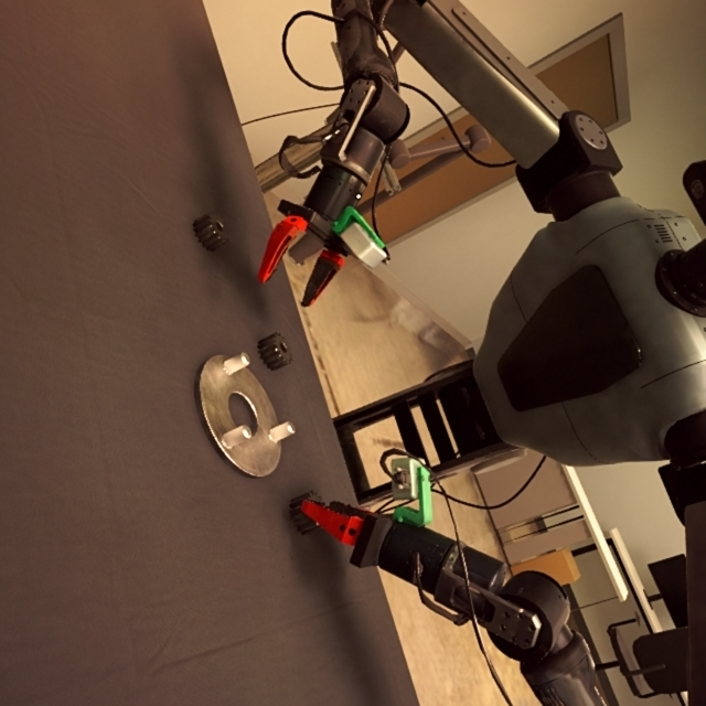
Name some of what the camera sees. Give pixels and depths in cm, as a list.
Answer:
- round metal plate [266, 434]: 70.4 cm
- gear [273, 349]: 78.5 cm

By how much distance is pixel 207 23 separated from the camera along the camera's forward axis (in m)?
1.166

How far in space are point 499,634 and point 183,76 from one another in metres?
0.855

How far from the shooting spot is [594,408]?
0.846 metres

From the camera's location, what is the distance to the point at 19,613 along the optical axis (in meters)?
0.375

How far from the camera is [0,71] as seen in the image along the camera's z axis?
0.574 metres

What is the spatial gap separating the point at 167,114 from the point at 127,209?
24.8cm

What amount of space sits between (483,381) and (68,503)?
737mm

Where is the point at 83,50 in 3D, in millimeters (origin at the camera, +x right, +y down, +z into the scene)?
(-304, -341, 722)

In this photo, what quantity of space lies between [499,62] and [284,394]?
0.536 metres

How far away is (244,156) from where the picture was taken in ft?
3.414

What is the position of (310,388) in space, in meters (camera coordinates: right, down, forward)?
(-0.058, 0.049, 0.882)

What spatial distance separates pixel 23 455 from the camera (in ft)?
1.391

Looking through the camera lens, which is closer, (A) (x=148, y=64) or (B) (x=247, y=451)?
(B) (x=247, y=451)

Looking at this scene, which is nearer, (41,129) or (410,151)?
(41,129)

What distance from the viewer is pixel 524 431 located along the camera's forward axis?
97.7 centimetres

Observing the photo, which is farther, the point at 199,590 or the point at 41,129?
the point at 41,129

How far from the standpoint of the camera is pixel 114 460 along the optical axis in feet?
1.624
